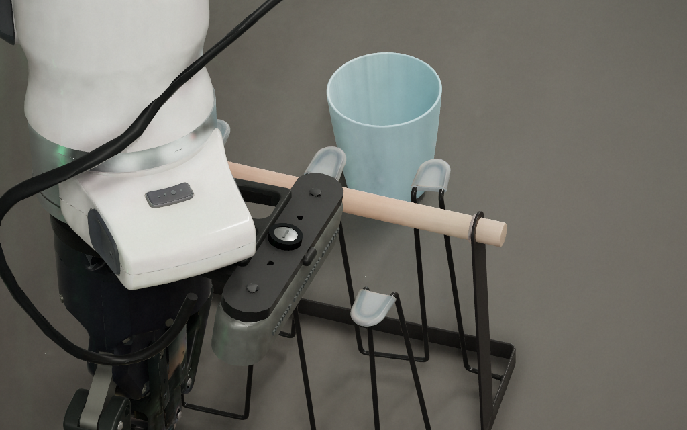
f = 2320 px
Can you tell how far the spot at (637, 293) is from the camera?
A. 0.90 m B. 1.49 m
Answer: B.
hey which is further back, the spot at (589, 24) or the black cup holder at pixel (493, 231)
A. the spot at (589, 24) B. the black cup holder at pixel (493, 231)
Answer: A.
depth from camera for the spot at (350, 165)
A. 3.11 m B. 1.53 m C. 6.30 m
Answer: B.
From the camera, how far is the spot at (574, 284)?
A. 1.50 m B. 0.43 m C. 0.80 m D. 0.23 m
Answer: A.
